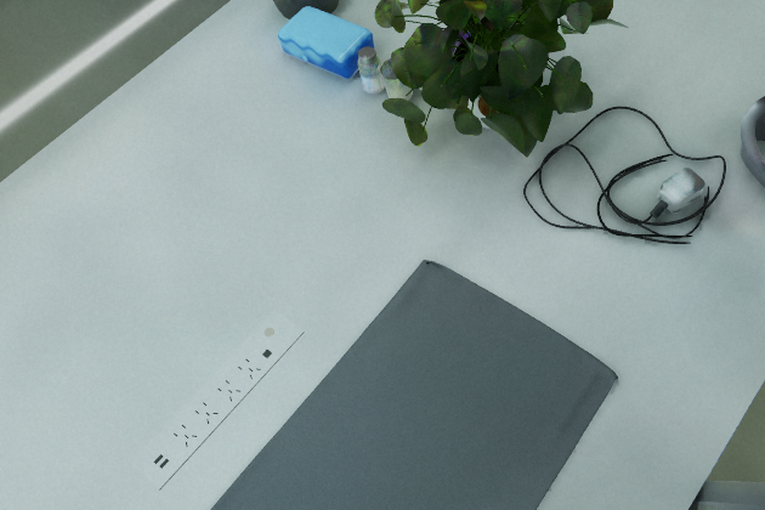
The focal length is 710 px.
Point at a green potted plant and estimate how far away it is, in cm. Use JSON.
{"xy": [477, 49], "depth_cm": 96.3}
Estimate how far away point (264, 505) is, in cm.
92.8
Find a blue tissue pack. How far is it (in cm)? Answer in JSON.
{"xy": [322, 47], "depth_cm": 126.5}
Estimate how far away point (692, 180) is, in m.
1.091
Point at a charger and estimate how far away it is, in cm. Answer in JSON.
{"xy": [689, 187], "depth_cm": 108.4}
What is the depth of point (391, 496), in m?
0.925
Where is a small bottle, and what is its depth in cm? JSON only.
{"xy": [368, 77], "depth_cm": 123.9}
